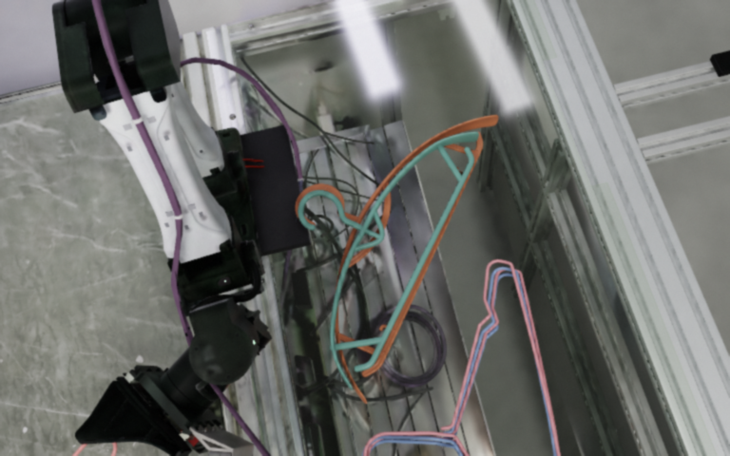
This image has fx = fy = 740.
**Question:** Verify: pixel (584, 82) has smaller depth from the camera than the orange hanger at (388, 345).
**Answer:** nope

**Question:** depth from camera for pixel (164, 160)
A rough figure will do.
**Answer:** 64cm

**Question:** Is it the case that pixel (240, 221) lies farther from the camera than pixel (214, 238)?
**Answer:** yep

